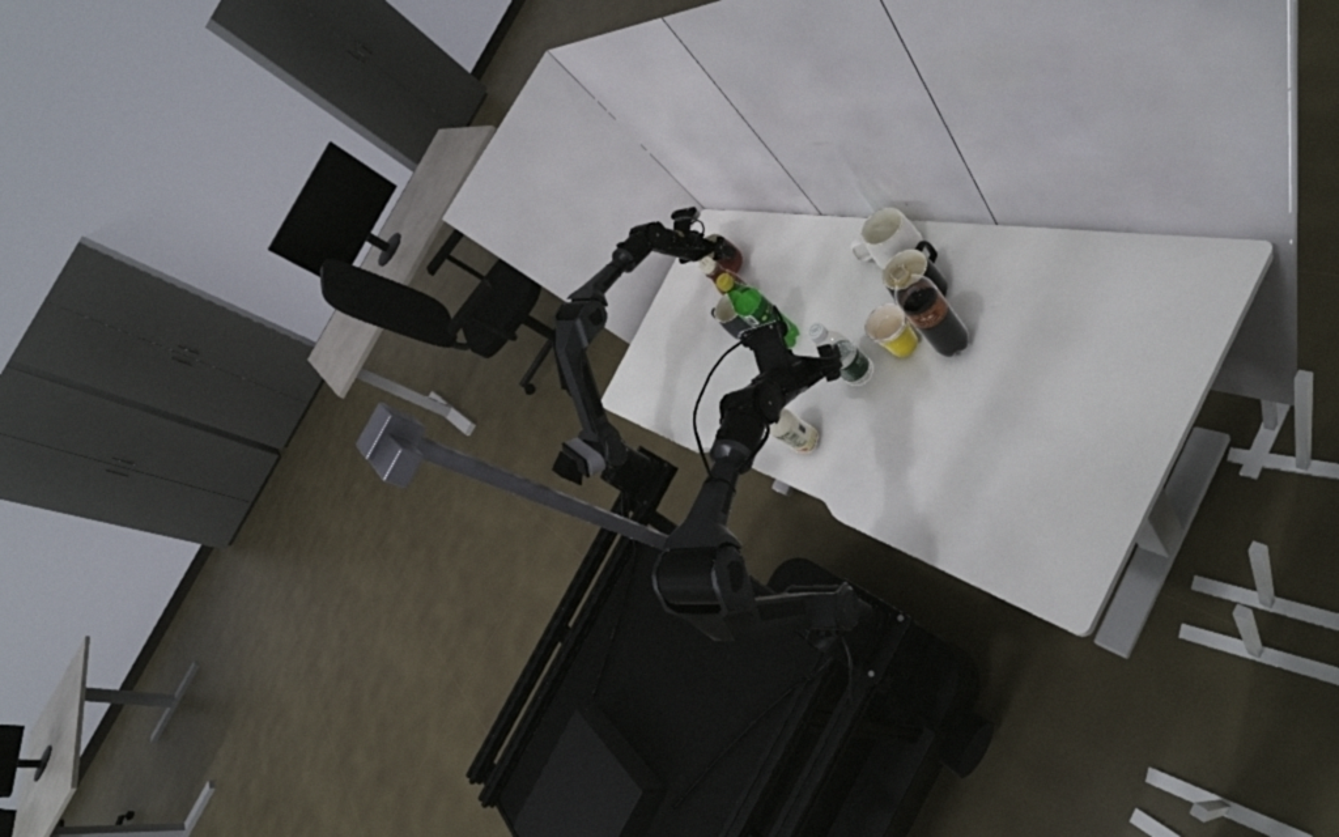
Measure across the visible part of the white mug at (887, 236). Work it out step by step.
Actual size ~ 12.3 cm
Edges: (863, 261), (906, 218)
Apparent size = sqrt((906 - 863)**2 + (261 - 218)**2) = 61 px
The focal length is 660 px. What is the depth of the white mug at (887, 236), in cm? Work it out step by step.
Distance = focal length * actual size / apparent size = 660 * 12.3 / 61 = 133.1 cm
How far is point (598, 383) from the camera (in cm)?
308.5
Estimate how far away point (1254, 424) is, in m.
1.449
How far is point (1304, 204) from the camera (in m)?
1.545
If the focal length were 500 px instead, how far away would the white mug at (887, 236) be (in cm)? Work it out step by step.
Distance = focal length * actual size / apparent size = 500 * 12.3 / 61 = 100.8 cm
